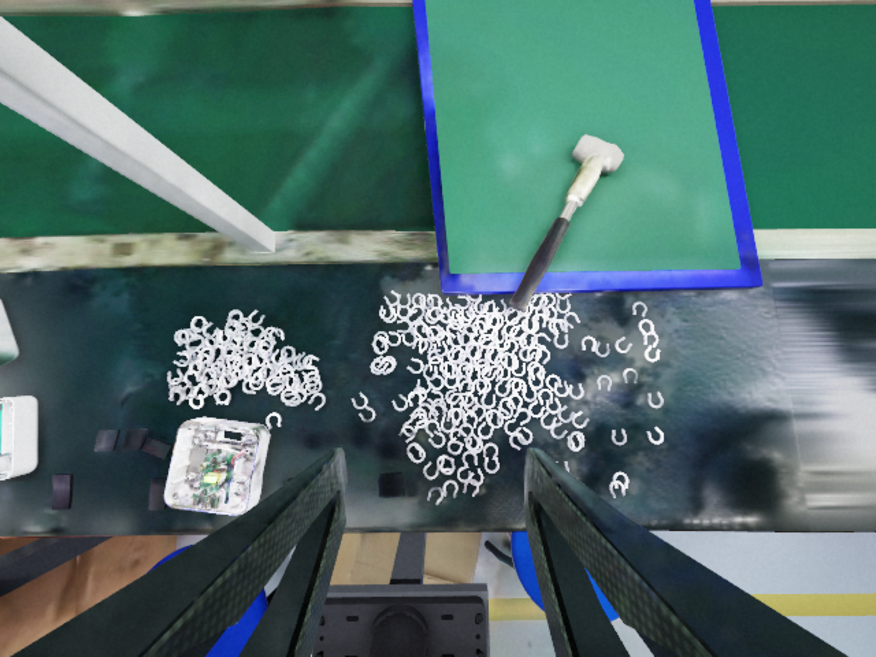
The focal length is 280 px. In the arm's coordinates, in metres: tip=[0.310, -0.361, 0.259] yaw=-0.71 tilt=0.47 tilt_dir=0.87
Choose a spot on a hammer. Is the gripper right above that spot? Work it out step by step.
Hammer: at (600, 159)
Spot straight below the gripper: (437, 387)
Error right in the image ≈ 0.213 m
Error up in the image ≈ 0.291 m
Image right, in the arm's axes = (cos(yaw), sin(yaw)) = (cos(-0.71), sin(-0.71)) = (0.758, -0.652)
Image up, in the arm's axes = (-sin(yaw), cos(yaw)) = (0.652, 0.758)
Move = error right * image right + error up * image up = 0.213 * (0.758, -0.652) + 0.291 * (0.652, 0.758) = (0.351, 0.082) m
New position = tip + move = (0.310, -0.361) + (0.351, 0.082) = (0.661, -0.279) m
Length of the move = sqrt(0.351^2 + 0.082^2) = 0.360 m
Lined up (within 0.02 m)? 0.360 >= 0.02, so no
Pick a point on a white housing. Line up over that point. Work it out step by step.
White housing: at (214, 478)
Spot straight below the gripper: (437, 387)
Error right in the image ≈ -0.264 m
Error up in the image ≈ -0.101 m
Image right, in the arm's axes = (cos(yaw), sin(yaw)) = (cos(-0.71), sin(-0.71)) = (0.758, -0.652)
Image up, in the arm's axes = (-sin(yaw), cos(yaw)) = (0.652, 0.758)
Move = error right * image right + error up * image up = -0.264 * (0.758, -0.652) + (-0.101) * (0.652, 0.758) = (-0.266, 0.096) m
New position = tip + move = (0.310, -0.361) + (-0.266, 0.096) = (0.044, -0.265) m
Length of the move = sqrt((-0.266)^2 + 0.096^2) = 0.283 m
Lined up before the move (within 0.02 m)? 0.283 >= 0.02, so no
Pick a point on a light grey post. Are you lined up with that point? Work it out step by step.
Light grey post: at (100, 132)
Spot straight below the gripper: (437, 387)
Error right in the image ≈ -0.224 m
Error up in the image ≈ 0.189 m
Image right, in the arm's axes = (cos(yaw), sin(yaw)) = (cos(-0.71), sin(-0.71)) = (0.758, -0.652)
Image up, in the arm's axes = (-sin(yaw), cos(yaw)) = (0.652, 0.758)
Move = error right * image right + error up * image up = -0.224 * (0.758, -0.652) + 0.189 * (0.652, 0.758) = (-0.047, 0.289) m
New position = tip + move = (0.310, -0.361) + (-0.047, 0.289) = (0.263, -0.072) m
Length of the move = sqrt((-0.047)^2 + 0.289^2) = 0.293 m
Lined up (within 0.02 m)? 0.293 >= 0.02, so no
